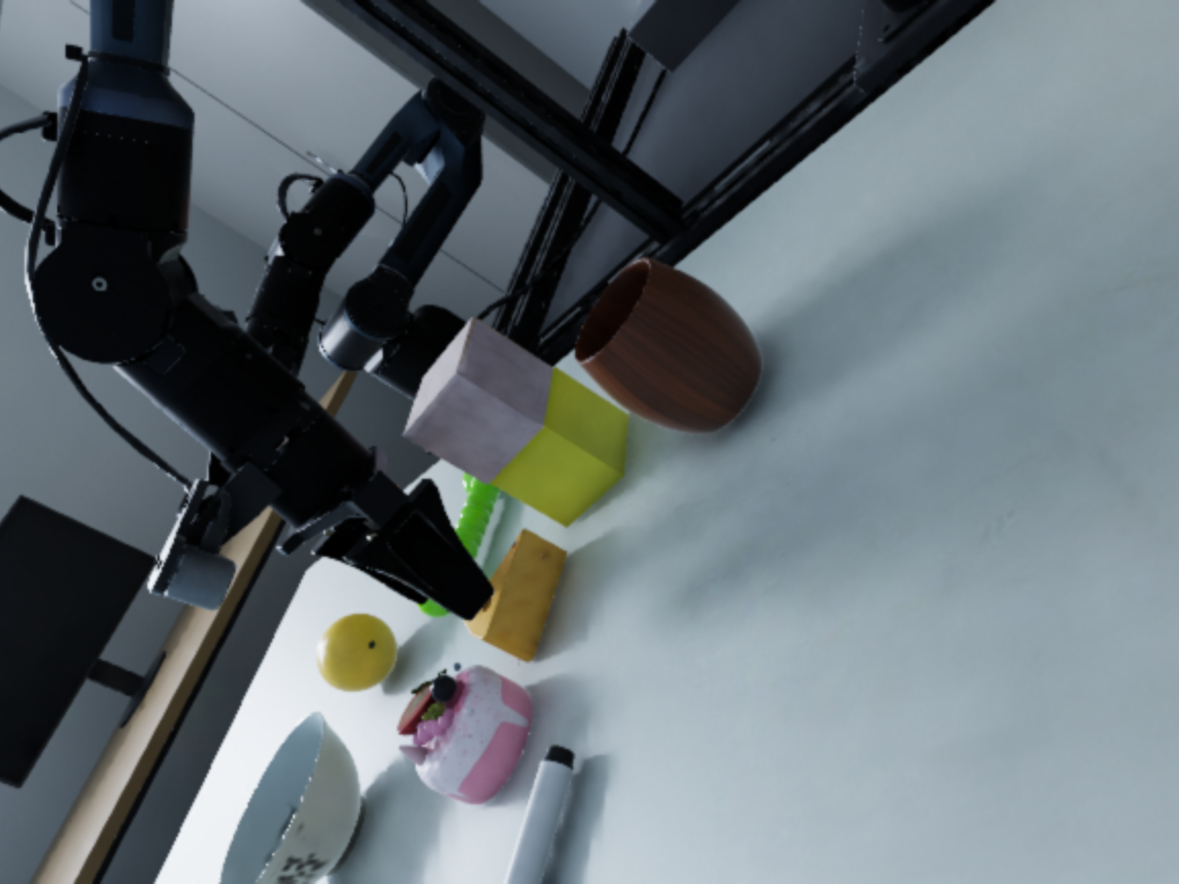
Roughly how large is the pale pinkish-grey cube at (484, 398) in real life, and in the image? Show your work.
Real size ≈ 8.2 cm
Opposite edges: (445, 460), (519, 346)
Size in the image = √((519 − 445)² + (460 − 346)²) = 136 px
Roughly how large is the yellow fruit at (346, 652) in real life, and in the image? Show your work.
Real size ≈ 5.8 cm
Opposite edges: (317, 652), (397, 652)
Size in the image = 397 − 317 = 80 px
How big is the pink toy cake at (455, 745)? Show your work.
Real size ≈ 6.6 cm
Opposite edges: (433, 789), (493, 670)
Size in the image = √((493 − 433)² + (789 − 670)²) = 133 px
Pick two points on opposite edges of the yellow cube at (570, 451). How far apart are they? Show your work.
Real size ≈ 8.3 cm
Opposite edges: (537, 511), (602, 397)
Size in the image = √((602 − 537)² + (511 − 397)²) = 131 px
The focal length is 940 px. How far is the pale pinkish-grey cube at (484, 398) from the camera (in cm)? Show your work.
Distance = focal length × real size / size in the image = 940 × 8.2 / 136 = 56.7 cm
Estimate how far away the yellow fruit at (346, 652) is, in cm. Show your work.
Distance = focal length × real size / size in the image = 940 × 5.8 / 80 = 68.2 cm
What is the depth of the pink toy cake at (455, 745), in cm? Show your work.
Distance = focal length × real size / size in the image = 940 × 6.6 / 133 = 46.6 cm
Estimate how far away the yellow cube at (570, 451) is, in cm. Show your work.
Distance = focal length × real size / size in the image = 940 × 8.3 / 131 = 59.6 cm
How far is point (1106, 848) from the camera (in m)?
0.222
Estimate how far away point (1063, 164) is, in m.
0.372
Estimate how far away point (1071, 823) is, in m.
0.232
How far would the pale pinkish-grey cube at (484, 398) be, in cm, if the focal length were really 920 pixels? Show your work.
Distance = focal length × real size / size in the image = 920 × 8.2 / 136 = 55.5 cm
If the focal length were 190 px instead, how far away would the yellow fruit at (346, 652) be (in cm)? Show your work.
Distance = focal length × real size / size in the image = 190 × 5.8 / 80 = 13.8 cm
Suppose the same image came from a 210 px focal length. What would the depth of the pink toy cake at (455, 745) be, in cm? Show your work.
Distance = focal length × real size / size in the image = 210 × 6.6 / 133 = 10.4 cm
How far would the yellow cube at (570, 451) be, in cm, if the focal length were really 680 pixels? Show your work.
Distance = focal length × real size / size in the image = 680 × 8.3 / 131 = 43.1 cm
